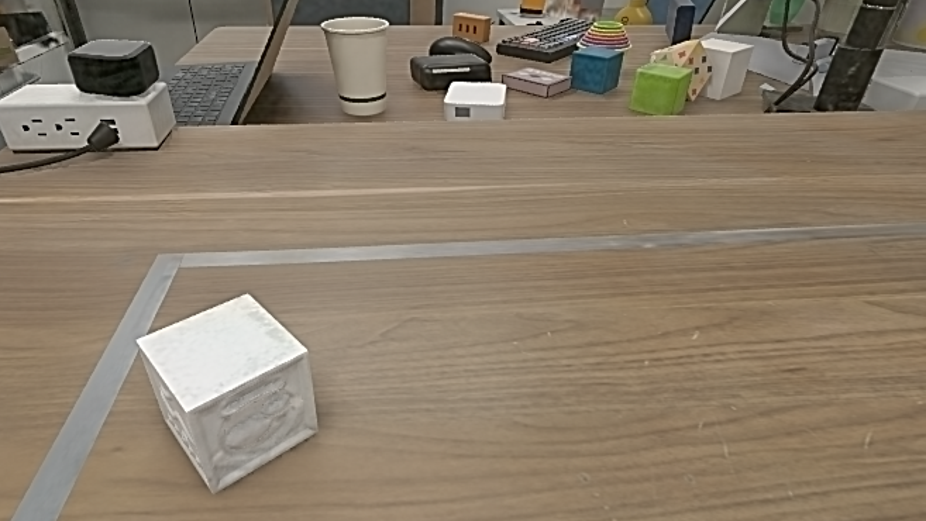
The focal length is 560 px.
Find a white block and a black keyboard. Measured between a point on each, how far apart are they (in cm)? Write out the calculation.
White block: at (234, 359), depth ≈ 22.6 cm
Black keyboard: at (560, 47), depth ≈ 97.7 cm
Difference in the image plane ≈ 58.6 cm
Depth difference = 97.7 − 22.6 = 75.1 cm
Straight-line distance = √(difference in the image plane² + depth difference²) = √(58.6² + 75.1²) = 95.3 cm
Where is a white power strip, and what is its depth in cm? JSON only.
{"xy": [26, 120], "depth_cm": 51.6}
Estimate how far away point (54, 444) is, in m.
0.256
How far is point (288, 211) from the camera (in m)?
0.440
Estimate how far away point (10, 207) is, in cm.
44.6
